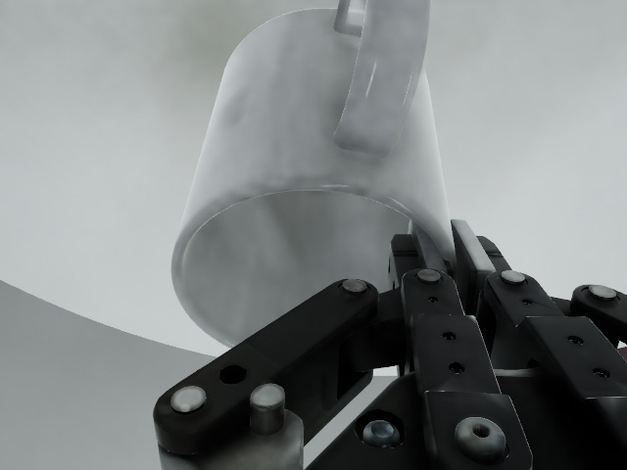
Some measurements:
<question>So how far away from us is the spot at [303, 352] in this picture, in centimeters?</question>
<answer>10.0 centimeters</answer>
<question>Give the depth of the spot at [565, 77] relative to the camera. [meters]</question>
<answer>0.308 meters</answer>
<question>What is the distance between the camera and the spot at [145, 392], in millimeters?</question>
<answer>743 millimeters</answer>
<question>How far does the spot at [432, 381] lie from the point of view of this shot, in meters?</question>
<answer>0.085 meters</answer>
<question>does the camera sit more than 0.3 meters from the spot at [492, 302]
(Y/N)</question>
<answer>N</answer>
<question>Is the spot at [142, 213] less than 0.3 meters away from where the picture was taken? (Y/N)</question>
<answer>N</answer>
